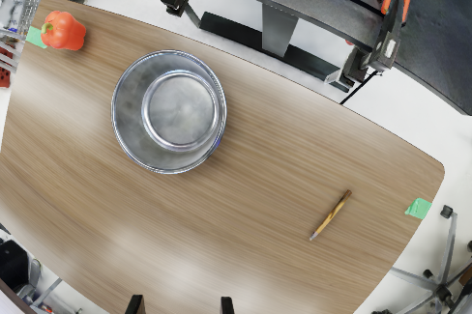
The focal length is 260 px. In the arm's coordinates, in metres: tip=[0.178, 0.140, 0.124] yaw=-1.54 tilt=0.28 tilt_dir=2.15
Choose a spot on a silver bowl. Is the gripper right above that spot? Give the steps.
Silver bowl: pixel (160, 93)
Going straight down, the gripper lands at: (224, 211)
Gap right in the picture ≈ -0.075 m
Gap up in the picture ≈ 0.134 m
Picture right, in the arm's axes = (cos(yaw), sin(yaw)) = (cos(-1.54), sin(-1.54)) = (0.031, -1.000)
Picture up, in the arm's axes = (-sin(yaw), cos(yaw)) = (1.000, 0.031)
Move = gap right × picture right + gap up × picture up = -0.075 × (0.031, -1.000) + 0.134 × (1.000, 0.031) = (0.132, 0.079) m
New position = tip + move = (0.178, 0.140) + (0.132, 0.079) = (0.310, 0.219) m
Distance to move = √(0.132² + 0.079²) = 0.154 m
Lined up (within 0.02 m)? 0.154 ≥ 0.02, so no
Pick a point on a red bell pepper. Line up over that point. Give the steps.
Red bell pepper: pixel (57, 36)
Going straight down, the gripper lands at: (224, 211)
Gap right in the picture ≈ -0.186 m
Gap up in the picture ≈ 0.205 m
Picture right, in the arm's axes = (cos(yaw), sin(yaw)) = (cos(-1.54), sin(-1.54)) = (0.031, -1.000)
Picture up, in the arm's axes = (-sin(yaw), cos(yaw)) = (1.000, 0.031)
Move = gap right × picture right + gap up × picture up = -0.186 × (0.031, -1.000) + 0.205 × (1.000, 0.031) = (0.199, 0.192) m
New position = tip + move = (0.178, 0.140) + (0.199, 0.192) = (0.377, 0.332) m
Distance to move = √(0.199² + 0.192²) = 0.277 m
Lined up to begin with (within 0.02 m)? 0.277 ≥ 0.02, so no
